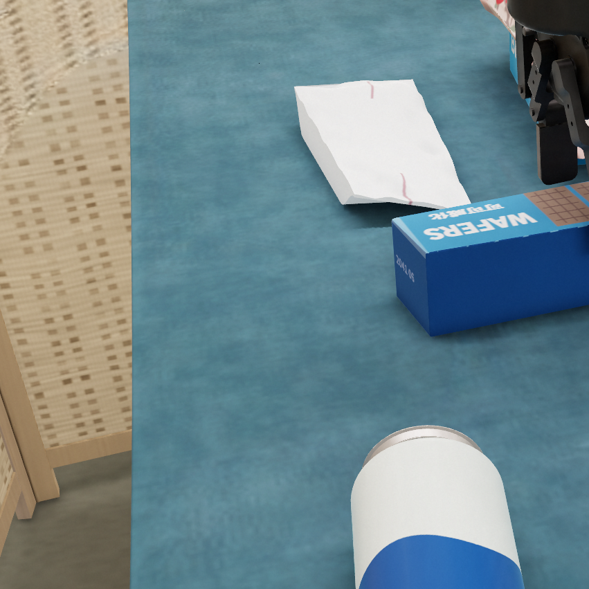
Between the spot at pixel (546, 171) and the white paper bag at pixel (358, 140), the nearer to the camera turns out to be the spot at pixel (546, 171).
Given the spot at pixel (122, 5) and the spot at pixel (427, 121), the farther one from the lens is the spot at pixel (122, 5).
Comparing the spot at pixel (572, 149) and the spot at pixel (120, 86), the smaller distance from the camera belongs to the spot at pixel (572, 149).
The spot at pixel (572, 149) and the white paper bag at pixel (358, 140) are 0.172 meters apart.
